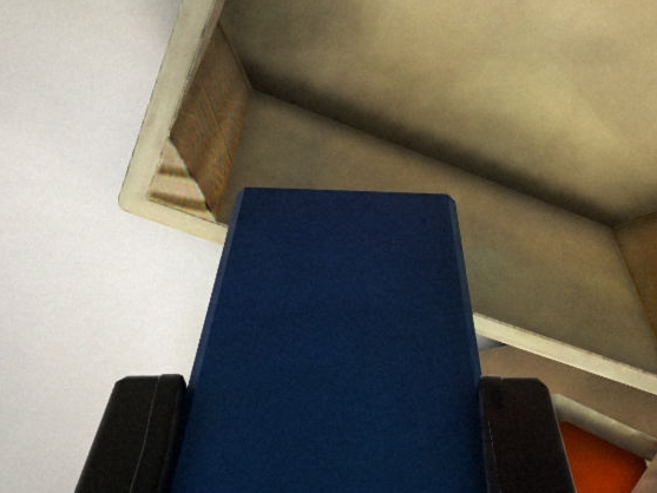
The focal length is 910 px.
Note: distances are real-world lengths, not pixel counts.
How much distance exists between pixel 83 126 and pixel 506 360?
4.90 inches

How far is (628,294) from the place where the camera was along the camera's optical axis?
0.20 meters

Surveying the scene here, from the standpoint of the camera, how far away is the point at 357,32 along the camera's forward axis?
200mm

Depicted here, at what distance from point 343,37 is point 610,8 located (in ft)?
0.19

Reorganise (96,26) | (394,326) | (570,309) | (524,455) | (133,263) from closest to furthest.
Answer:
(524,455)
(394,326)
(570,309)
(96,26)
(133,263)

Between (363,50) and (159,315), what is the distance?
0.10 meters

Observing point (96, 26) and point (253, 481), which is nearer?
point (253, 481)

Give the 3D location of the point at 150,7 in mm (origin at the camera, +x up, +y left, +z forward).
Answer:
(53, 39, 204)

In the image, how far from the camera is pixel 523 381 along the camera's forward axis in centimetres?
8.4

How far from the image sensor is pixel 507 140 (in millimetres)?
212

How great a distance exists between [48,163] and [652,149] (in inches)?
5.75

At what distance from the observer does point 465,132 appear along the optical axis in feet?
0.69

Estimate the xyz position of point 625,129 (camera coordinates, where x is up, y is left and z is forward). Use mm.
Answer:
(27, -69, 209)

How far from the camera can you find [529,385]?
0.08m

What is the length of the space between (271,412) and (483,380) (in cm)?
2.0

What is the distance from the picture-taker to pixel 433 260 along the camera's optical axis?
0.11 metres

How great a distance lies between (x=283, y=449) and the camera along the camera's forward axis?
0.08 metres

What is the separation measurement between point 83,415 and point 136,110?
4.04 inches

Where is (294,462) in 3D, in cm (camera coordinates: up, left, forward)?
(-1.9, 0.3, 8.0)

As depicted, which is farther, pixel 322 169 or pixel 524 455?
pixel 322 169

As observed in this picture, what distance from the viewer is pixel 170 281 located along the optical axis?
0.24 meters

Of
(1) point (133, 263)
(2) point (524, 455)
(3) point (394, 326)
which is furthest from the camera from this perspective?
(1) point (133, 263)

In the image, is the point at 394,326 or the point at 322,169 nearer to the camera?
the point at 394,326
